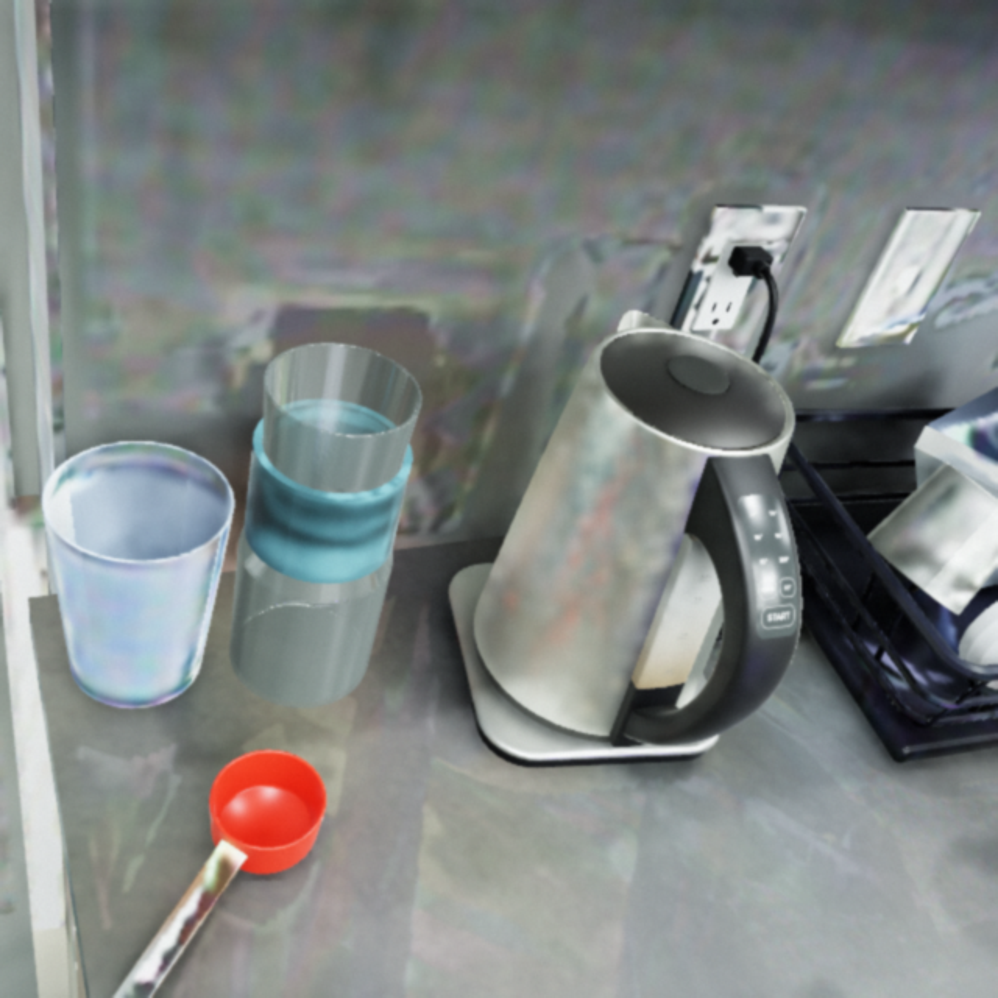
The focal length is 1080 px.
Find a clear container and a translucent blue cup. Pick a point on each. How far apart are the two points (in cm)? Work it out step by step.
Clear container: pixel (281, 626), depth: about 61.3 cm
Translucent blue cup: pixel (139, 537), depth: about 65.1 cm
Difference across the image: about 10.5 cm
Depth difference = 65.1 - 61.3 = 3.8 cm
Straight-line distance = sqrt(difference across the image^2 + depth difference^2) = sqrt(10.5^2 + 3.8^2) = 11.2 cm
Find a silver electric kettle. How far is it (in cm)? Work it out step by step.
Location: (622, 644)
Edges: (585, 740), (754, 361)
Size in the image = sqrt((754 - 585)^2 + (740 - 361)^2) = 415 px
Real size: about 24.9 cm
Distance from the camera = focal length * real size / size in the image = 1080 * 24.9 / 415 = 64.8 cm
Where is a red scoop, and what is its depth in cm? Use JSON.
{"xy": [258, 796], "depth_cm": 59.4}
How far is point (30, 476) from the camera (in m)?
0.762
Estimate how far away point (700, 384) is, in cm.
58.0
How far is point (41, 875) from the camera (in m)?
1.035
